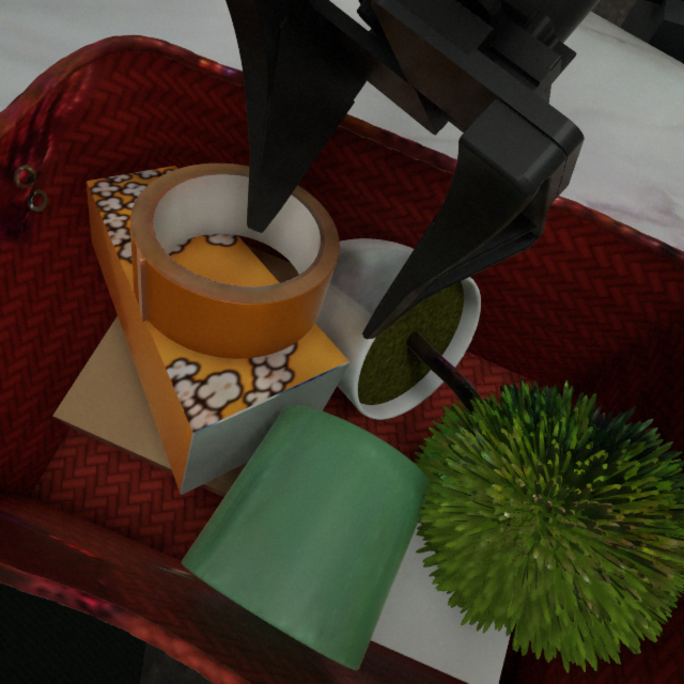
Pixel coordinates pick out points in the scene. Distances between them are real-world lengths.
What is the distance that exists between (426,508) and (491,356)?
7.73 inches

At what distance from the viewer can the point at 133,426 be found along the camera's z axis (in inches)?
12.87

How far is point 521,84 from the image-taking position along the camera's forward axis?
4.75 inches

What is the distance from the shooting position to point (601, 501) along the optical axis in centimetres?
20.7

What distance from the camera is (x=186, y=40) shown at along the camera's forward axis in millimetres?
507

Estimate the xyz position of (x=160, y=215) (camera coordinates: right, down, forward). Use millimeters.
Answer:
(-85, -59, 258)

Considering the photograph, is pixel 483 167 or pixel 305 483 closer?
pixel 483 167

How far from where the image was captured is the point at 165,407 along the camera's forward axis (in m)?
0.268

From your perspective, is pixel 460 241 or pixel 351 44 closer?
pixel 460 241

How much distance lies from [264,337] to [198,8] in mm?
432

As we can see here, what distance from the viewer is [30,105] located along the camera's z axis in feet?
0.873

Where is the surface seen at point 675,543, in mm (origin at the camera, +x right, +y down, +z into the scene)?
(116, 70, 192)

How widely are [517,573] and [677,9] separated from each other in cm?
64.3

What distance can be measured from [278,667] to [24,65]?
1.710 feet

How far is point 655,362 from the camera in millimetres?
301

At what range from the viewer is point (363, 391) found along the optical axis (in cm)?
30.5

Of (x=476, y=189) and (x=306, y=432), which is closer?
(x=476, y=189)
